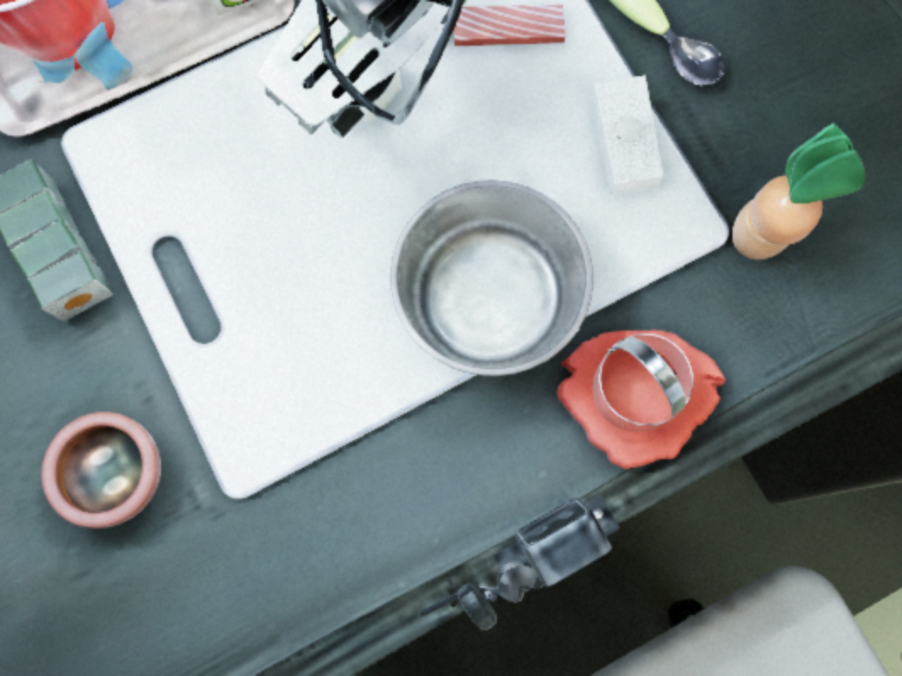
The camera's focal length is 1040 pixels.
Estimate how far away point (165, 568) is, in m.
0.637
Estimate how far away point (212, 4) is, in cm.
72.5
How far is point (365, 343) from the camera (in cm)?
66.2
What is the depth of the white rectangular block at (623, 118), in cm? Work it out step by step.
Real size ≈ 7.4 cm
Edge pixels: (616, 79), (636, 191)
Size in pixels = sqrt((636 - 616)^2 + (191 - 79)^2) = 114 px
Depth = focal length * real size / size in pixels = 1040 * 7.4 / 114 = 67.5 cm
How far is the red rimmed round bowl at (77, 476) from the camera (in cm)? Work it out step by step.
Real size ≈ 7.0 cm
Edge pixels: (42, 470), (160, 470)
Size in pixels = 160 - 42 = 118 px
Depth = focal length * real size / size in pixels = 1040 * 7.0 / 118 = 61.7 cm
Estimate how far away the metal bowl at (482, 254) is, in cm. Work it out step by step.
Real size ≈ 12.1 cm
Edge pixels: (390, 277), (593, 277)
Size in pixels = 593 - 390 = 203 px
Depth = focal length * real size / size in pixels = 1040 * 12.1 / 203 = 62.0 cm
